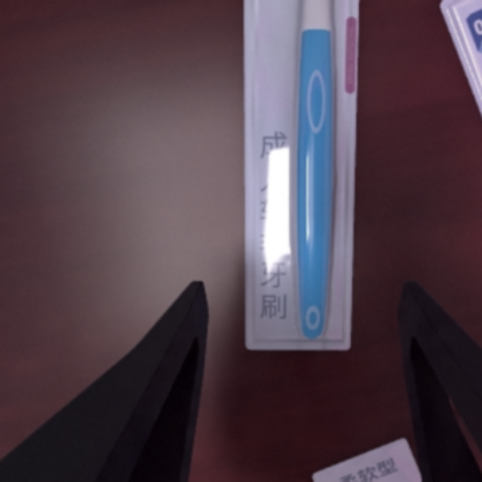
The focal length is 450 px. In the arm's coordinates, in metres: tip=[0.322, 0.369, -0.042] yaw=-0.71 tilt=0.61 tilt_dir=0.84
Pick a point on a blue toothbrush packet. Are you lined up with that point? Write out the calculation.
Blue toothbrush packet: at (323, 50)
Spot straight below the gripper: (300, 274)
Error right in the picture ≈ 0.009 m
Error up in the picture ≈ 0.076 m
Picture right, in the arm's axes = (cos(yaw), sin(yaw)) = (cos(-0.71), sin(-0.71)) = (0.758, -0.652)
Picture up, in the arm's axes = (-sin(yaw), cos(yaw)) = (0.652, 0.758)
Move = error right * picture right + error up * picture up = 0.009 * (0.758, -0.652) + 0.076 * (0.652, 0.758) = (0.056, 0.052) m
New position = tip + move = (0.322, 0.369) + (0.056, 0.052) = (0.378, 0.421) m
Distance to move = sqrt(0.056^2 + 0.052^2) = 0.076 m
Lined up (within 0.02 m)? 0.076 >= 0.02, so no
